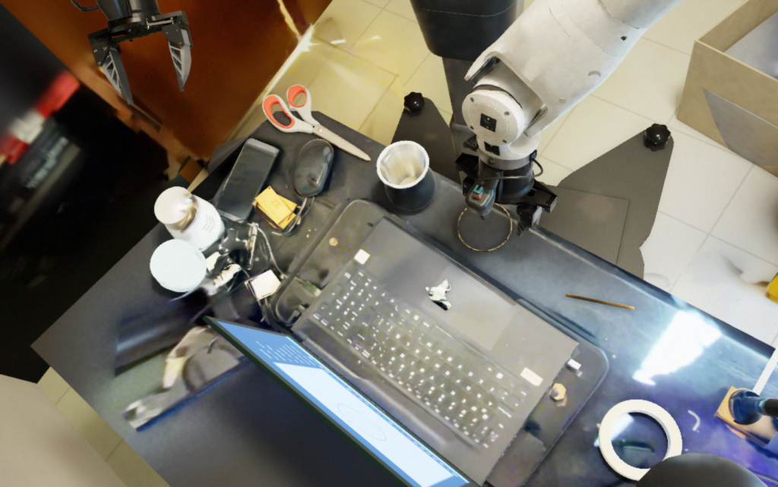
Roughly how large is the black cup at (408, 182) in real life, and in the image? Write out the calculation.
Real span ≈ 11.5 cm
Edge pixels: (395, 142), (417, 209)
Span in pixels = √((417 − 395)² + (209 − 142)²) = 71 px
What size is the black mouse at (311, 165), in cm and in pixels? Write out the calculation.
Real span ≈ 10.7 cm
Edge pixels: (302, 195), (321, 139)
Span in pixels = √((321 − 302)² + (195 − 139)²) = 59 px
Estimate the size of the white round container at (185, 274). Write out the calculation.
Real span ≈ 9.1 cm
Edge pixels: (158, 245), (197, 284)
Span in pixels = √((197 − 158)² + (284 − 245)²) = 55 px
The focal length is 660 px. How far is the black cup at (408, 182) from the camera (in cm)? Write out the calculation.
Distance = focal length × real span ÷ span in pixels = 660 × 11.5 ÷ 71 = 106.9 cm
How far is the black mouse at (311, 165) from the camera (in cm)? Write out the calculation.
Distance = focal length × real span ÷ span in pixels = 660 × 10.7 ÷ 59 = 119.7 cm
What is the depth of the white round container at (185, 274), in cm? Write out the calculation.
Distance = focal length × real span ÷ span in pixels = 660 × 9.1 ÷ 55 = 109.2 cm
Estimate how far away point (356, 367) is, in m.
0.994
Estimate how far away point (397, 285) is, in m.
1.027
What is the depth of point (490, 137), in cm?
77.2
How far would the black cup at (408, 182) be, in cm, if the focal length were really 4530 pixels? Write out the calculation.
Distance = focal length × real span ÷ span in pixels = 4530 × 11.5 ÷ 71 = 733.7 cm
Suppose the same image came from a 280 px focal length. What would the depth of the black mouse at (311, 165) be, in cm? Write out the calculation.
Distance = focal length × real span ÷ span in pixels = 280 × 10.7 ÷ 59 = 50.8 cm
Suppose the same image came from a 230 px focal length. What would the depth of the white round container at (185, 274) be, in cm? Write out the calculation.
Distance = focal length × real span ÷ span in pixels = 230 × 9.1 ÷ 55 = 38.1 cm
